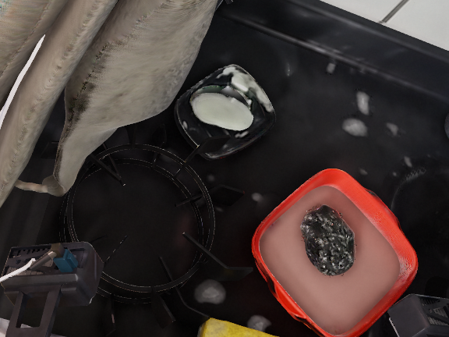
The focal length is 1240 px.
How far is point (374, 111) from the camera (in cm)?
128.6
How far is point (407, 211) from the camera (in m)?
1.32
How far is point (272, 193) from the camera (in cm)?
121.2
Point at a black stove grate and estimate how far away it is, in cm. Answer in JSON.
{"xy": [231, 274], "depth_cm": 110.3}
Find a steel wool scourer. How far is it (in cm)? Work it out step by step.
Position in the image: (337, 247)
Edge pixels: (320, 206), (339, 275)
Size in the image = √((339 − 320)² + (275 − 206)²) = 72 px
Real size ≈ 6.6 cm
Depth = focal length × real size / size in the image = 1240 × 6.6 / 72 = 113.7 cm
